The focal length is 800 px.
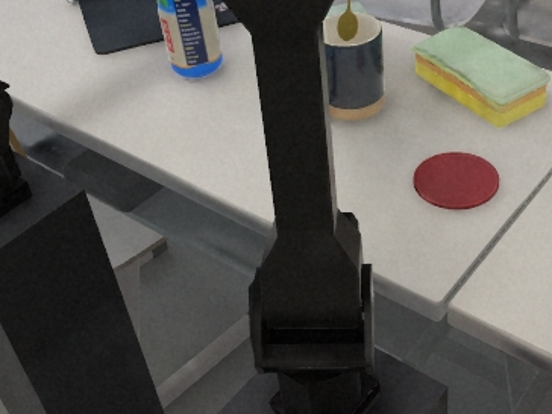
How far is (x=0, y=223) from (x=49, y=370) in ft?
0.644

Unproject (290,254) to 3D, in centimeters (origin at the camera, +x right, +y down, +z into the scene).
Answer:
(1.0, 3.1, 54.2)

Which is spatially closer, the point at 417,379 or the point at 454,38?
the point at 417,379

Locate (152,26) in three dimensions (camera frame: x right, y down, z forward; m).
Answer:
(-0.176, -0.259, 1.149)

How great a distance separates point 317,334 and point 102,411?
1.823ft

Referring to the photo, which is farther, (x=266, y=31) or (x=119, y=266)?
(x=119, y=266)

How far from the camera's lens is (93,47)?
112.7 cm

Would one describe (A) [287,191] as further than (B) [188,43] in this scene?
No

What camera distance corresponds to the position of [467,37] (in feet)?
3.135

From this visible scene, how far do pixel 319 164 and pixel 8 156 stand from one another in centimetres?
48.1

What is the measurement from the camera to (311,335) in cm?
59.8

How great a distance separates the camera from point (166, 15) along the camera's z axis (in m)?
0.981

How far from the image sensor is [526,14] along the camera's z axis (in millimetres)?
1777

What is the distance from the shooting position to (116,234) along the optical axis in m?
1.353

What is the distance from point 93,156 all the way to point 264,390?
59.8cm

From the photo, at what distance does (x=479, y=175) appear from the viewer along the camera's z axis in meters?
0.825

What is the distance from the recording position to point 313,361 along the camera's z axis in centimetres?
56.3
